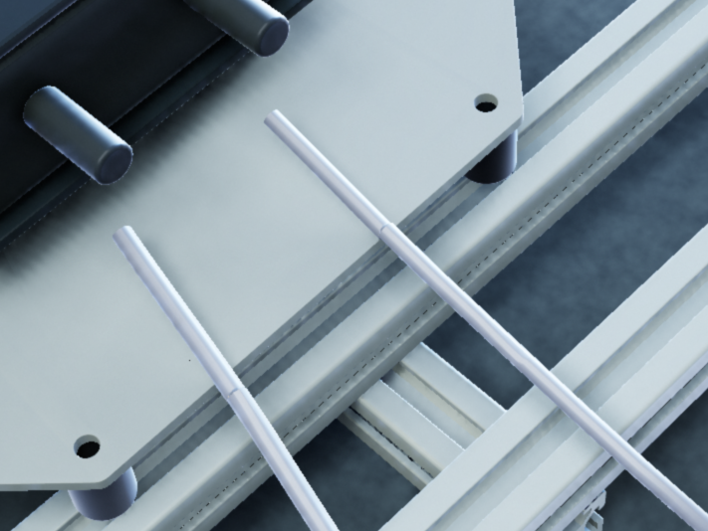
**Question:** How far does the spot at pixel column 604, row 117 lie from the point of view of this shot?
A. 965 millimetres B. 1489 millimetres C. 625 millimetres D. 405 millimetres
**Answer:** D

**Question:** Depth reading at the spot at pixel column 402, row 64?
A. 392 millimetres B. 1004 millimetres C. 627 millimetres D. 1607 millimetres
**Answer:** A

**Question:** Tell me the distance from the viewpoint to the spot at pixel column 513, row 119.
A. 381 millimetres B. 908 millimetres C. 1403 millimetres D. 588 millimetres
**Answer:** A

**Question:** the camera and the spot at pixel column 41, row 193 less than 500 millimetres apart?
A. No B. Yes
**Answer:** B

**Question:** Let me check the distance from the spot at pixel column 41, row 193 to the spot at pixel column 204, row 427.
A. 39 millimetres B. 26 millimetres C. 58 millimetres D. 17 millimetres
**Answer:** C

